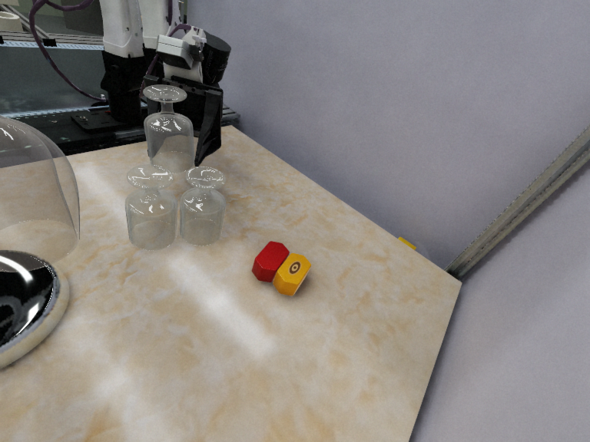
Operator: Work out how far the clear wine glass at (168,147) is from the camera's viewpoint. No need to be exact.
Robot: approx. 41 cm
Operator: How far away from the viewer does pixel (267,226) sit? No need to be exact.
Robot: approx. 53 cm
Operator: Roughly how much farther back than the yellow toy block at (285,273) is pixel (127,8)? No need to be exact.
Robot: approx. 8 cm
